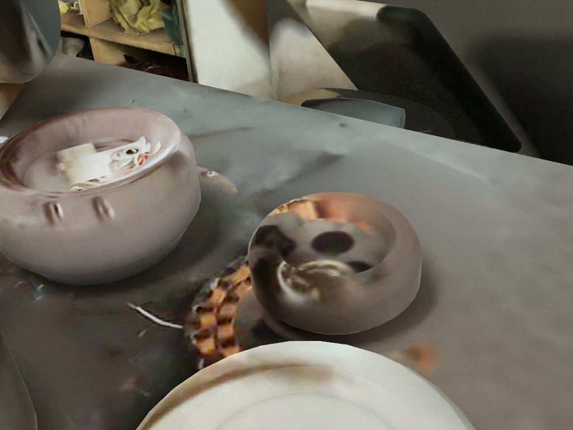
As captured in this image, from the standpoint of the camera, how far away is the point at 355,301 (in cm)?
39.1

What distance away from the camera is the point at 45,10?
0.684 m

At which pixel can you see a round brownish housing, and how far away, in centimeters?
(102,214), 43.0 centimeters

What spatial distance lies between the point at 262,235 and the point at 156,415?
15.3 cm

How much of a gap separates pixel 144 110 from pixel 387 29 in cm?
74.3

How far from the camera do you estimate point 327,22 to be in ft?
4.058

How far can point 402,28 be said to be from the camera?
1148 millimetres

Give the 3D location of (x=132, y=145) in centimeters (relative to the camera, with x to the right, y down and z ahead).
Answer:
(-12.1, -5.5, 51.6)

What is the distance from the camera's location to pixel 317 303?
39.2 centimetres

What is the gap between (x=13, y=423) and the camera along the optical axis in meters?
0.291

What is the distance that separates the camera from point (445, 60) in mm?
1158

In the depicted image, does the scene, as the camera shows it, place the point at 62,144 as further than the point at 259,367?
Yes

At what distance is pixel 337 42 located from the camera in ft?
4.161

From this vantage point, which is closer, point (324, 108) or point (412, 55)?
point (324, 108)

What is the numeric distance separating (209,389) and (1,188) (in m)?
0.222

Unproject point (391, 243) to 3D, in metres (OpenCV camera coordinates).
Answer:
(0.069, 0.019, 0.429)

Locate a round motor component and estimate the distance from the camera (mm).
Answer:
(315, 284), 395 mm

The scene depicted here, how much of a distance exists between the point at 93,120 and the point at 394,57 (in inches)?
31.56

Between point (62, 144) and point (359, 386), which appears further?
point (62, 144)
